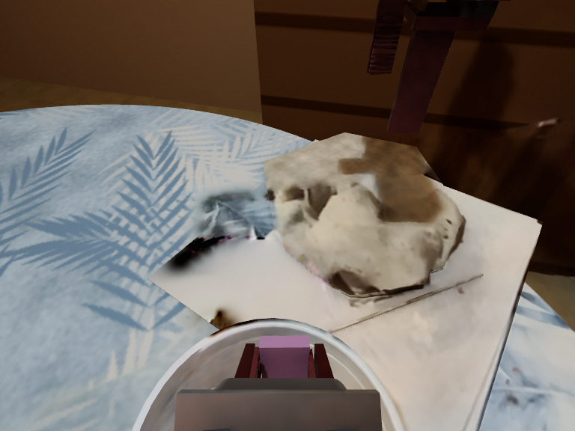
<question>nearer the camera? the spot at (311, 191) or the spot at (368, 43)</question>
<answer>the spot at (311, 191)</answer>
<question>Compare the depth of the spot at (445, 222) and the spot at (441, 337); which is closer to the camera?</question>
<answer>the spot at (441, 337)</answer>
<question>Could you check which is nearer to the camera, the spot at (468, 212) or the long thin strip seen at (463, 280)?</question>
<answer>the long thin strip seen at (463, 280)</answer>
